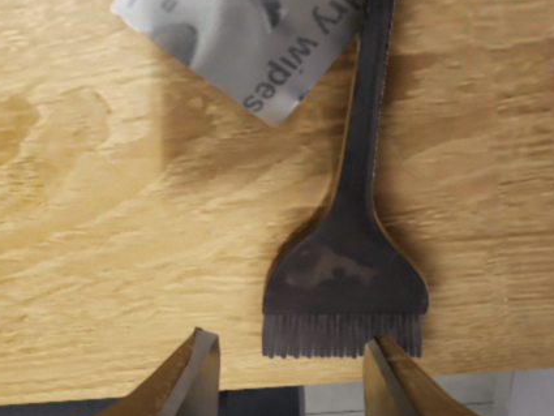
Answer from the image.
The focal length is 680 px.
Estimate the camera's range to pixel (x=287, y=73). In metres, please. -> 0.172 m.
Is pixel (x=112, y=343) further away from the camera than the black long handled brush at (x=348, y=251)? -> Yes.
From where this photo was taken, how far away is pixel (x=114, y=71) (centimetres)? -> 17.4 cm.
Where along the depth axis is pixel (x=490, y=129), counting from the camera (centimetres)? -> 18.7 cm.
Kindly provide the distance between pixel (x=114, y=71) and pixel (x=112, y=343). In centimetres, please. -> 11.1 cm.
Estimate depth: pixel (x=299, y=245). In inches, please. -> 8.0 in.
